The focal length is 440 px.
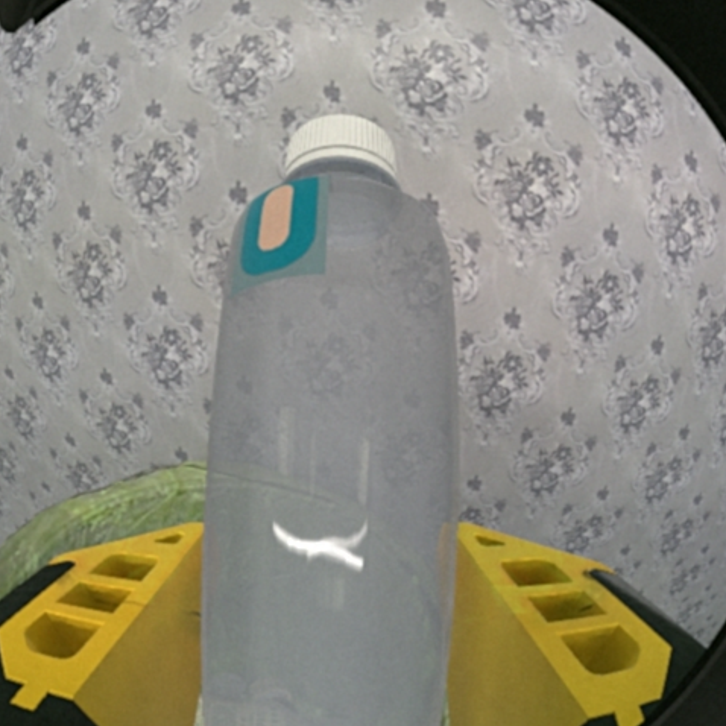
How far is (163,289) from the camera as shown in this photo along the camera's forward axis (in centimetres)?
27.2

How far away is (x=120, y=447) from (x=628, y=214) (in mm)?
415

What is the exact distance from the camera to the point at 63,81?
213 millimetres

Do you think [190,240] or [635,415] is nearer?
[190,240]

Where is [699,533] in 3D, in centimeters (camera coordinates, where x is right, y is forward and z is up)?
(34.5, 32.8, -15.1)

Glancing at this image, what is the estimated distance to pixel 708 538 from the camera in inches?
13.00

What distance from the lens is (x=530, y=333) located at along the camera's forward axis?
271 mm

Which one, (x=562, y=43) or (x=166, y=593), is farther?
(x=562, y=43)

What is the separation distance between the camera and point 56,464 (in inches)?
13.24

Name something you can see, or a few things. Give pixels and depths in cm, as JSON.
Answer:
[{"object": "plastic bottle", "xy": [365, 596], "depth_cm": 6.0}]

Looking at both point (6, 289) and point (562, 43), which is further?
point (6, 289)

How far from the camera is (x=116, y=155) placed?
237 mm

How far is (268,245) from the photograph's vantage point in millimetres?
80

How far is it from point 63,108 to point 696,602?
0.777 m

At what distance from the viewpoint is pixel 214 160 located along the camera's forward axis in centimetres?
24.0

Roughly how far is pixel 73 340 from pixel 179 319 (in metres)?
0.099

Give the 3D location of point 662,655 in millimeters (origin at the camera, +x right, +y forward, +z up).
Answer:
(41, 39, -35)

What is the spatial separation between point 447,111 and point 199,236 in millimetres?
167
